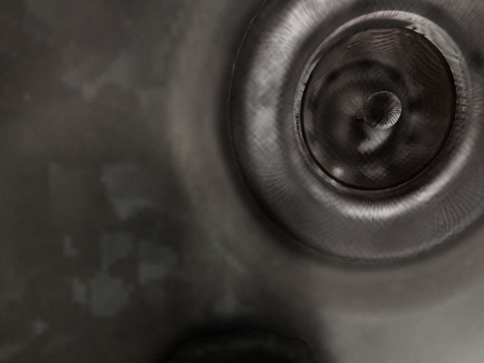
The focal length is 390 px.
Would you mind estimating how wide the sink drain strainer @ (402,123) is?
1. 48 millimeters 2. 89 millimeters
1.
